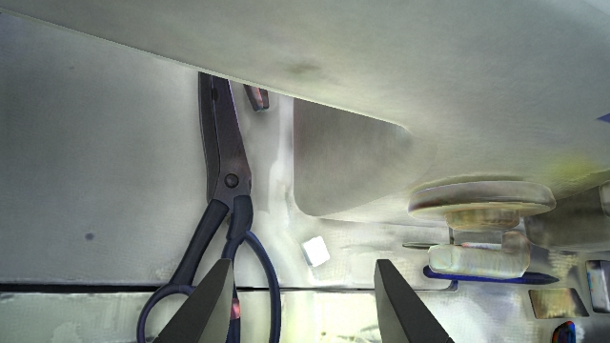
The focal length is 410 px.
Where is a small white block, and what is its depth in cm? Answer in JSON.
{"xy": [317, 249], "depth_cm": 26.6}
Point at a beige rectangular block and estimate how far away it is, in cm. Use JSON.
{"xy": [568, 300], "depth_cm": 37.7}
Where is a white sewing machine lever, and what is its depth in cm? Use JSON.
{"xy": [498, 265], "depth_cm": 23.8}
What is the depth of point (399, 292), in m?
0.116
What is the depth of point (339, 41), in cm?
9.3
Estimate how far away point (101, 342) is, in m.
0.207
